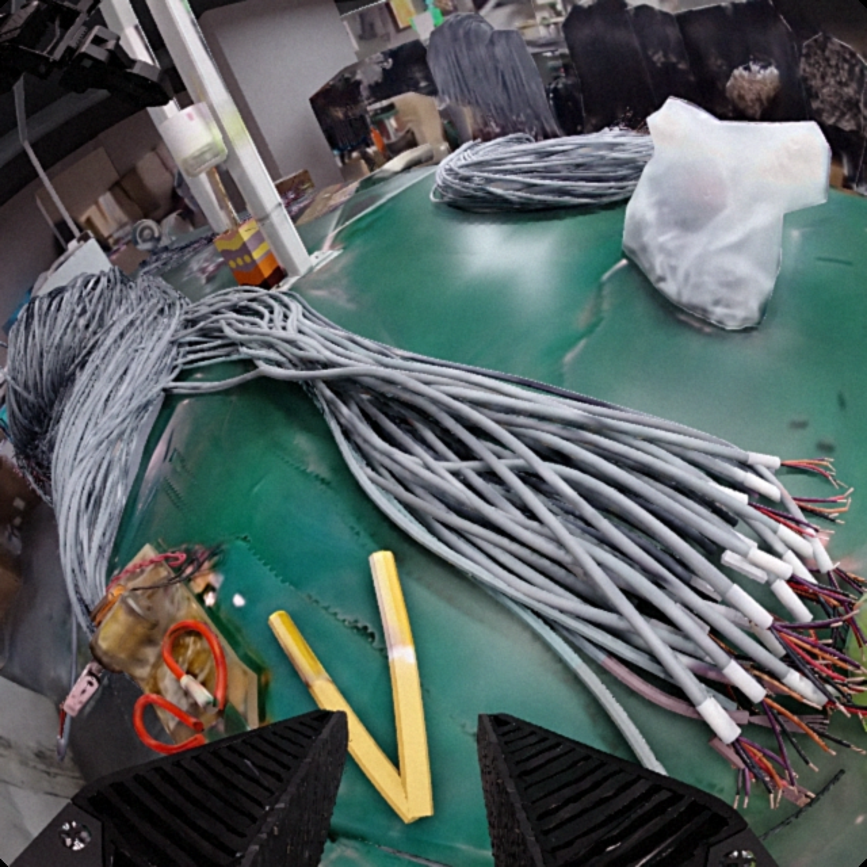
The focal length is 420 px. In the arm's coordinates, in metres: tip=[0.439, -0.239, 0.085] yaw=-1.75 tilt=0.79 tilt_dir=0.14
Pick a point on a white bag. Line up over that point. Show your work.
White bag: at (701, 191)
Where the gripper would land: (504, 734)
Error right in the image ≈ 0.238 m
Error up in the image ≈ 0.335 m
Image right, in the arm's axes = (cos(yaw), sin(yaw)) = (cos(-1.75), sin(-1.75)) = (-0.178, -0.984)
Image up, in the arm's axes = (-sin(yaw), cos(yaw)) = (0.984, -0.178)
Move = error right × image right + error up × image up = 0.238 × (-0.178, -0.984) + 0.335 × (0.984, -0.178) = (0.287, -0.294) m
New position = tip + move = (0.439, -0.239) + (0.287, -0.294) = (0.726, -0.533) m
Distance to move = √(0.287² + (-0.294)²) = 0.411 m
Already lined up (within 0.02 m)? 0.411 ≥ 0.02, so no
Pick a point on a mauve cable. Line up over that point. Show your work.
Mauve cable: at (694, 713)
Where the gripper would land: (504, 734)
Error right in the image ≈ 0.090 m
Error up in the image ≈ -0.007 m (measured in the arm's xy plane; from this camera angle, the point appears above the landing spot)
Image right, in the arm's axes = (cos(yaw), sin(yaw)) = (cos(-1.75), sin(-1.75)) = (-0.178, -0.984)
Image up, in the arm's axes = (-sin(yaw), cos(yaw)) = (0.984, -0.178)
Move = error right × image right + error up × image up = 0.090 × (-0.178, -0.984) + (-0.007) × (0.984, -0.178) = (-0.023, -0.087) m
New position = tip + move = (0.439, -0.239) + (-0.023, -0.087) = (0.416, -0.326) m
Distance to move = √((-0.023)² + (-0.087)²) = 0.090 m
Already lined up (within 0.02 m)? 0.090 ≥ 0.02, so no
